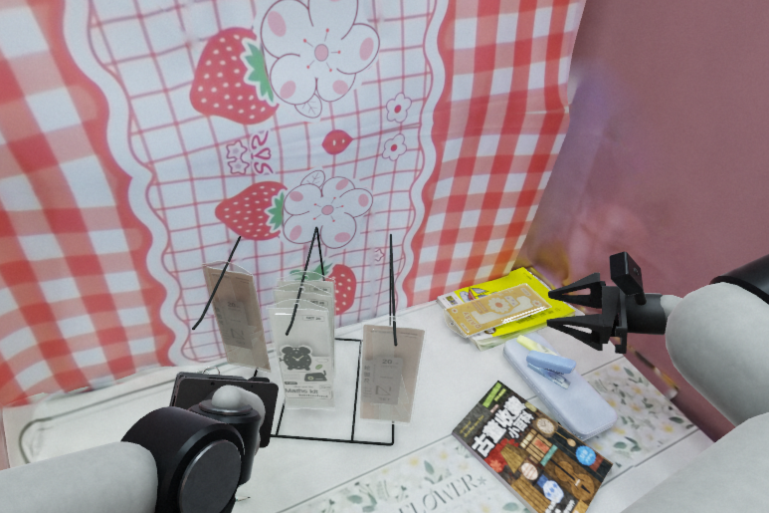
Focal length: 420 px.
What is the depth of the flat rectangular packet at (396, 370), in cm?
59.1
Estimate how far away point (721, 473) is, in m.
0.159
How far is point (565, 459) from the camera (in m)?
0.649
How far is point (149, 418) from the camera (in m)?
0.274
